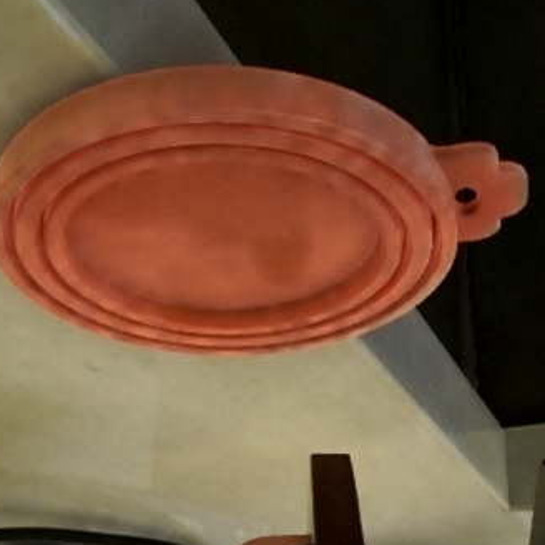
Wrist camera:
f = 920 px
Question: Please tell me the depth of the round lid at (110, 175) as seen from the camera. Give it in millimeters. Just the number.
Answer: 164

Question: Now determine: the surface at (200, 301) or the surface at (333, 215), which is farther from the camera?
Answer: surface at (200, 301)

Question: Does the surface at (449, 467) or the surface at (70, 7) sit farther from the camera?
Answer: surface at (449, 467)

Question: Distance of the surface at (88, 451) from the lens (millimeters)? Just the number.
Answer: 335

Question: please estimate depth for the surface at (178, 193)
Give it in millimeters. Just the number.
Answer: 179

